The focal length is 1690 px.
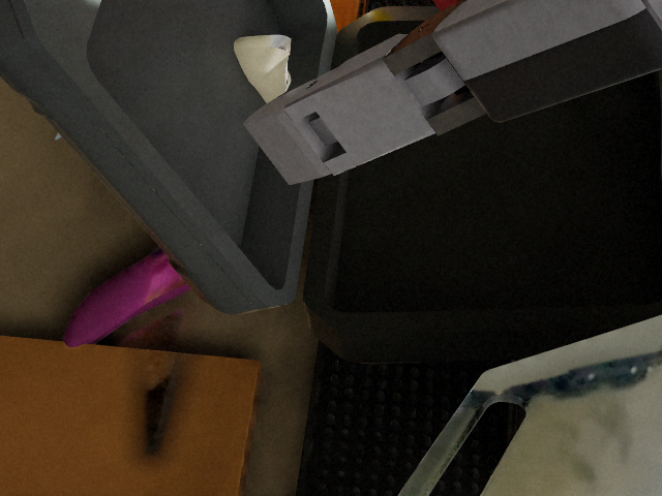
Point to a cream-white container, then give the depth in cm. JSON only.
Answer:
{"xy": [263, 54], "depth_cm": 103.1}

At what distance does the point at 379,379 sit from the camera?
38.40 inches

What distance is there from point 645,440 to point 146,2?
37.3 cm

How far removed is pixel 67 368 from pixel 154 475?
95 mm

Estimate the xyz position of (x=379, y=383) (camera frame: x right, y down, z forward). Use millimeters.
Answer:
(28, 78, 976)

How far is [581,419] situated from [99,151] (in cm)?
26.8

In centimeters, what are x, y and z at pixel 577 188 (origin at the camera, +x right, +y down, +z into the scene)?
(14.8, -3.6, 101.5)

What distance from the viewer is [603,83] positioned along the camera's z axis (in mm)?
558

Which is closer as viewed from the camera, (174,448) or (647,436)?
(647,436)

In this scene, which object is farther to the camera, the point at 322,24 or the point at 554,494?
the point at 322,24

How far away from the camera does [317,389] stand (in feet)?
3.197

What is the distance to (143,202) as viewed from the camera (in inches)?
33.53

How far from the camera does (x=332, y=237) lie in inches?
38.13

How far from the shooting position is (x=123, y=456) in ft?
3.102

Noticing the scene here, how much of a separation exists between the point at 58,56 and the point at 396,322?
24.2 centimetres

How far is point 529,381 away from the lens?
2.720 ft

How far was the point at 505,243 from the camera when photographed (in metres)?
0.989

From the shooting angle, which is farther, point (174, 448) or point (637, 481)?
point (174, 448)
